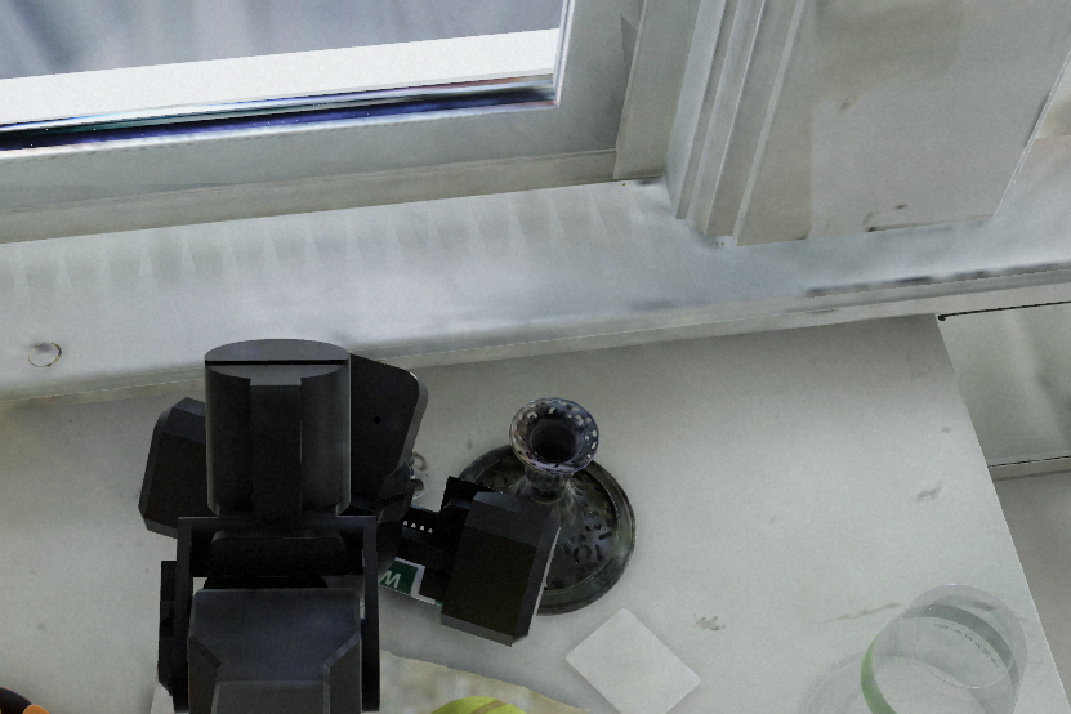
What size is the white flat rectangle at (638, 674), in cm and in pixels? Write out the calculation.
Physical span: about 5.0 cm
Endpoints: (595, 631), (671, 707)
Span in the image = sqrt((671 - 595)^2 + (707 - 631)^2) = 107 px
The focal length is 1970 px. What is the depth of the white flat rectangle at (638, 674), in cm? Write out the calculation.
Distance from the camera = focal length * physical span / span in the image = 1970 * 5.0 / 107 = 92.1 cm
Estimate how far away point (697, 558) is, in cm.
96.0
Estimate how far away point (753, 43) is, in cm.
85.8
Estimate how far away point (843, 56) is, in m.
0.857
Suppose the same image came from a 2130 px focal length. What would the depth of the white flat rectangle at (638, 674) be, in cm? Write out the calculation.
Distance from the camera = focal length * physical span / span in the image = 2130 * 5.0 / 107 = 99.5 cm
